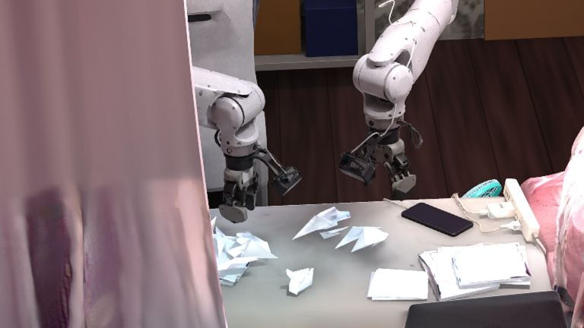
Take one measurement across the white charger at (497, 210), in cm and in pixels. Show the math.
Real size: about 5.5 cm
Opposite edges: (488, 211), (513, 209)
Size in pixels = sqrt((513 - 488)^2 + (211 - 209)^2) = 25 px
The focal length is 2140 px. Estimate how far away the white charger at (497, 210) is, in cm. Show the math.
Depth = focal length * real size / size in pixels = 2140 * 5.5 / 25 = 470.8 cm
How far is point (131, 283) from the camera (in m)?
3.960
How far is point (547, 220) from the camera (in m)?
4.511
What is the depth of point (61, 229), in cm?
392.7
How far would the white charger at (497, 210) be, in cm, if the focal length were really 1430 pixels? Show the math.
Depth = focal length * real size / size in pixels = 1430 * 5.5 / 25 = 314.6 cm
